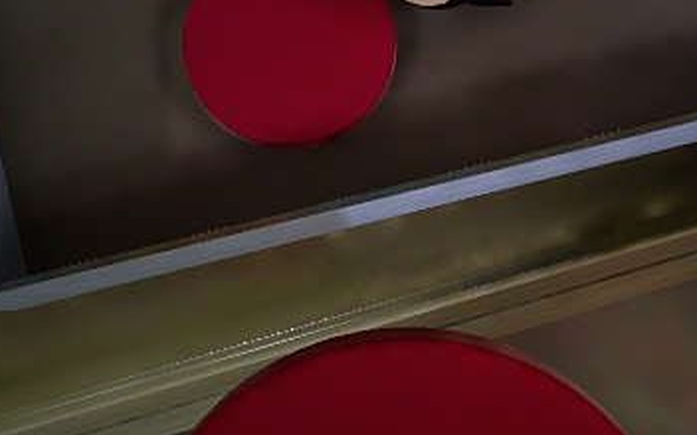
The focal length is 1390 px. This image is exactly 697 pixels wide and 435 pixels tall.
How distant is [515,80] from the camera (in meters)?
0.297

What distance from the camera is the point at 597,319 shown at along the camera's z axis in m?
0.659

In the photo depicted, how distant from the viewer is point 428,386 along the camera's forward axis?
10.8cm

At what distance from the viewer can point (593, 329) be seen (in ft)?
2.159

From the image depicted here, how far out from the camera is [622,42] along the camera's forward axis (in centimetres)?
29.8

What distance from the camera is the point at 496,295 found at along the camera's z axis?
40.8cm

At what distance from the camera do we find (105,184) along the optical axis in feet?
0.973

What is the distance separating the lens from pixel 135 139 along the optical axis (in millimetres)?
298

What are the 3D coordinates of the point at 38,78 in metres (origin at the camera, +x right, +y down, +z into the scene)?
(-0.066, -0.030, 0.300)

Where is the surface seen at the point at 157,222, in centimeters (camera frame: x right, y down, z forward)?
(-4.0, 0.1, 29.5)

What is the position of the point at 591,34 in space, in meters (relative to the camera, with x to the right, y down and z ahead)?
(0.053, -0.040, 0.298)

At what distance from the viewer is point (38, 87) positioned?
30.0cm
